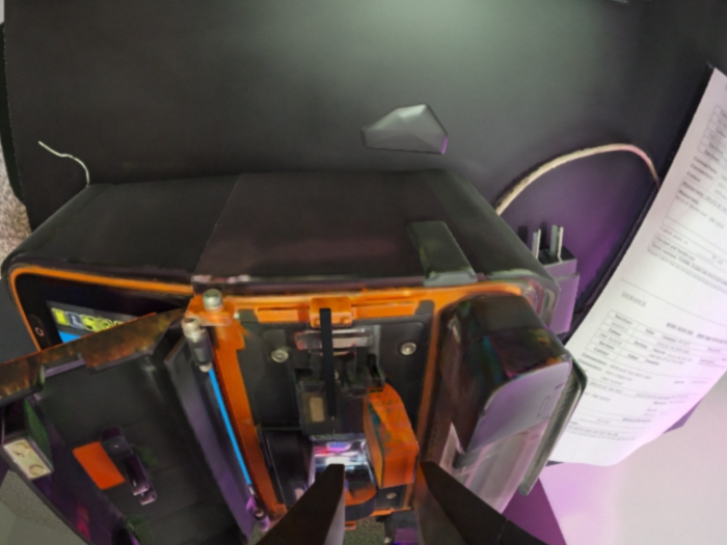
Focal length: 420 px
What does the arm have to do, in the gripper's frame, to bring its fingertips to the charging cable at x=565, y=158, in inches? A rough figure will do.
Looks like 4 inches to the right, 3 inches up and 4 inches forward.
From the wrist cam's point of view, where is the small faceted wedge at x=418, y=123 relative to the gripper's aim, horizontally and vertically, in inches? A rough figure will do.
You'd go 1 inch to the right and 4 inches up.
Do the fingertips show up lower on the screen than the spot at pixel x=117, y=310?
Yes.
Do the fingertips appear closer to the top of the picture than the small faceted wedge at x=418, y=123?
No.
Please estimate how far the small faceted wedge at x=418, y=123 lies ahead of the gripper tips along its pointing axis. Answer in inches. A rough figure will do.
That'd be 4 inches.
